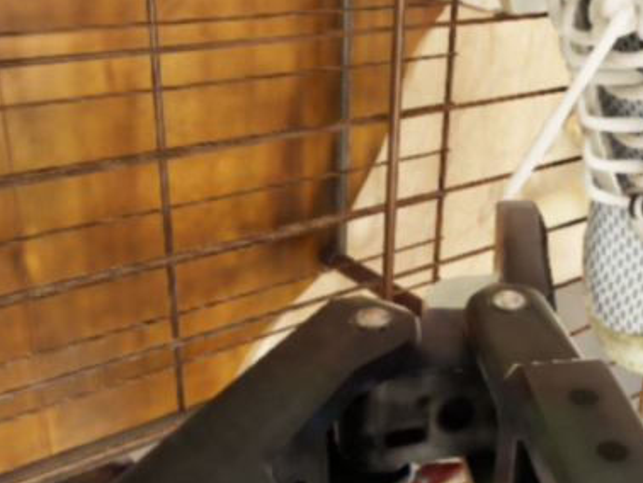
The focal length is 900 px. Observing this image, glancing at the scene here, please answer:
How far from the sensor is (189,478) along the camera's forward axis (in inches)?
3.52

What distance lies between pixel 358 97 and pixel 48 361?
0.29 metres

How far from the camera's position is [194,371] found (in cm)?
70.0

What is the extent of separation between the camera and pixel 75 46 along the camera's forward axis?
569mm

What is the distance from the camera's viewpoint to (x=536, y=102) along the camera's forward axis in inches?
32.33

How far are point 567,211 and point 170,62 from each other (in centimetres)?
37.2

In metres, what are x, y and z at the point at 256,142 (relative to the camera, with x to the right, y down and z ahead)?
(-0.019, -0.030, 0.283)

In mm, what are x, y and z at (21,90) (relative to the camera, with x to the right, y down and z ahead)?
(-170, -85, 559)

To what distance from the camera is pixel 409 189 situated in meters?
0.76

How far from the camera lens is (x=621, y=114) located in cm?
30.9

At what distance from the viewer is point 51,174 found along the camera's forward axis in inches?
9.88

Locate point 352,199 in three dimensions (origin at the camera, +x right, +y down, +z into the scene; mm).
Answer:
(26, -33, 735)

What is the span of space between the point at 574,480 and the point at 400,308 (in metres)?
0.04

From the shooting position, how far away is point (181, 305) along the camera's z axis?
0.67m

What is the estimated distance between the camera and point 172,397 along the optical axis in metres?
0.70
